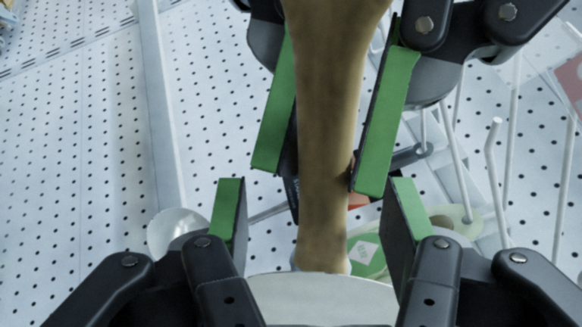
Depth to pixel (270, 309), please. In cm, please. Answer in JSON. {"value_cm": 25.8}
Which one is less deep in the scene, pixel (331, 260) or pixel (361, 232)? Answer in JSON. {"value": "pixel (331, 260)"}
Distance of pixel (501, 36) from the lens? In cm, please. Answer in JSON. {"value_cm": 13.4}
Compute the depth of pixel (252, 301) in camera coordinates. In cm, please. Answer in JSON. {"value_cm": 12.2}
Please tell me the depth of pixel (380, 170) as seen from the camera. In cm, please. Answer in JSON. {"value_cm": 13.9}
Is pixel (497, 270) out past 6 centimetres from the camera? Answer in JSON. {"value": true}
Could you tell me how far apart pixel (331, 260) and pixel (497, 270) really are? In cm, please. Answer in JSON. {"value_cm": 7.0}
